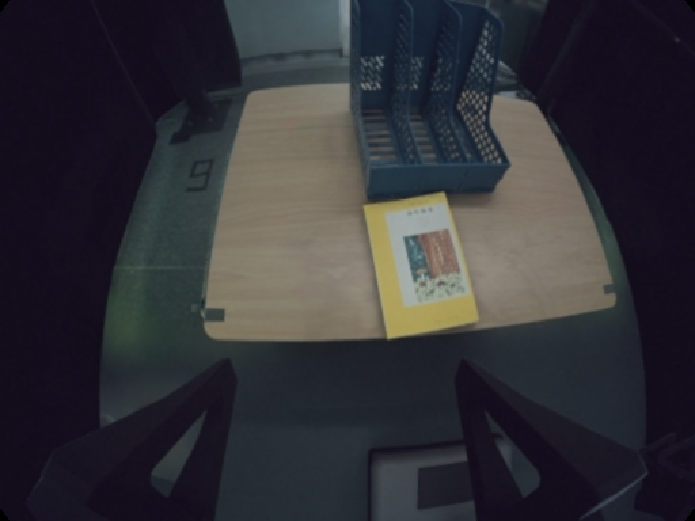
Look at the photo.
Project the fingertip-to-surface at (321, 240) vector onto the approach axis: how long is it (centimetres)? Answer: In the pointing direction, the distance still to close between the jaws and the surface at (321, 240) is 36.9 centimetres.
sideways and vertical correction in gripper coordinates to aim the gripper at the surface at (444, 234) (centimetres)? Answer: The alignment correction needed for the surface at (444, 234) in the end effector's frame is 15.7 centimetres to the right and 7.7 centimetres down.
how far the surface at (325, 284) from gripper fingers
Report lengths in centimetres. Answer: Distance from the claw tips to the surface at (325, 284) is estimated at 34.8 centimetres.
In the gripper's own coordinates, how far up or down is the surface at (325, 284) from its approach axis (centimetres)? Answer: The gripper's vertical error to the surface at (325, 284), expressed in its own frame, is 14.7 centimetres down.
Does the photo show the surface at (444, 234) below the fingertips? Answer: No.
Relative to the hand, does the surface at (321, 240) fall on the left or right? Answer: To center on the surface at (321, 240), the arm must translate left.
